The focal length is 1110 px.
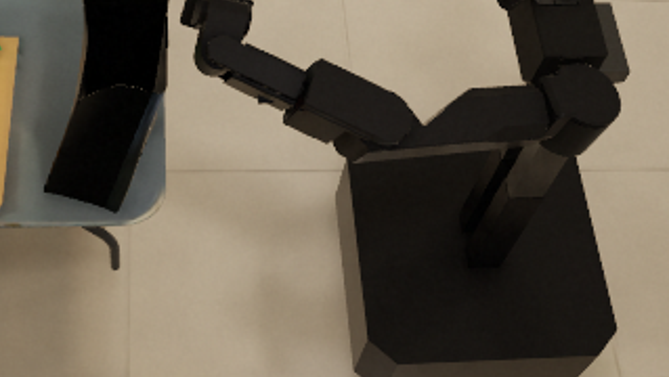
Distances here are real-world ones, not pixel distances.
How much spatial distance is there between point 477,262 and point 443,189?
0.725ft

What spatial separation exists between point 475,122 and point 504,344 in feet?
3.330

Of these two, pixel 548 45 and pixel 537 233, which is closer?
pixel 548 45

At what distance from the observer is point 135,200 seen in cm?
205.8

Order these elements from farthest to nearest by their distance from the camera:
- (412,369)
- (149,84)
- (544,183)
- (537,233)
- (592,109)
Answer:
(537,233) > (412,369) > (544,183) > (149,84) > (592,109)

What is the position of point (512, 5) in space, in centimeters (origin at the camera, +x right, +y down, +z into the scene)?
(29.2, -30.0, 179.3)

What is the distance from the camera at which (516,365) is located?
8.537ft

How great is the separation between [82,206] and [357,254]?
0.803 m

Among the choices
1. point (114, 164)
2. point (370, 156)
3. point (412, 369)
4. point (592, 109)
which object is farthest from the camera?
point (412, 369)

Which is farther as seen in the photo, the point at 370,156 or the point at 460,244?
the point at 460,244

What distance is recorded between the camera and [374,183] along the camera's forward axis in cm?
273.3

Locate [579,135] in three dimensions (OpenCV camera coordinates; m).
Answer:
(0.393, -0.085, 1.762)

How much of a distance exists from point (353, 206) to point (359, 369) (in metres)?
0.392

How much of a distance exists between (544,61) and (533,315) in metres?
0.975

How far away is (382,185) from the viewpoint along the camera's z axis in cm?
273.4

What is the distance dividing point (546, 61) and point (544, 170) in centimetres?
50.1

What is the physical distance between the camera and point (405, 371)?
2564 mm

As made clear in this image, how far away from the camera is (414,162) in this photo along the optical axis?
278.0 centimetres

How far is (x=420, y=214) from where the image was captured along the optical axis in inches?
106.66

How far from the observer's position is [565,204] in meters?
2.785

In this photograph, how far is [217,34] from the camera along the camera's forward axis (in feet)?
5.179

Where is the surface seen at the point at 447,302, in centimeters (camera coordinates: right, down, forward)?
(26.6, 26.7, 260.5)

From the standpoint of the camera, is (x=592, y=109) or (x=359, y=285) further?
(x=359, y=285)
